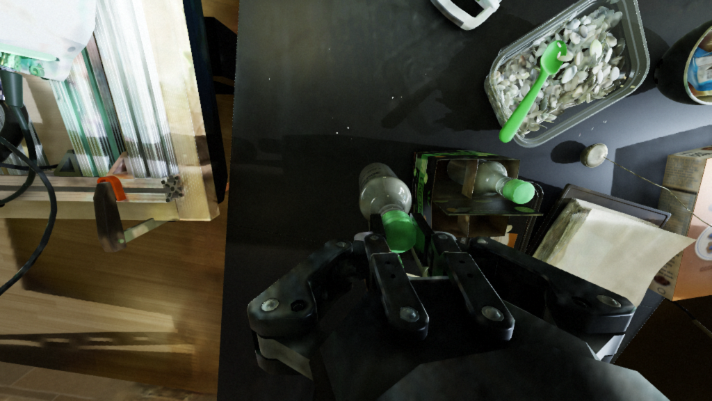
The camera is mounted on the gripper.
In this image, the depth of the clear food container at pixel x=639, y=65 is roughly 30.5cm.
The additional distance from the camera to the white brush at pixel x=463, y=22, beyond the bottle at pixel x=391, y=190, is 12.8cm.
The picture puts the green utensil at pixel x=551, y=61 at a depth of 32.2cm.
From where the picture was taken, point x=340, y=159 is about 40.5cm away.
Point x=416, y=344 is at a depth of 6.6cm.
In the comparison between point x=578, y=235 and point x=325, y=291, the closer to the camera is point x=325, y=291.
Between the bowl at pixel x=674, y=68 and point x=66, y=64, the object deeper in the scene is the bowl at pixel x=674, y=68.
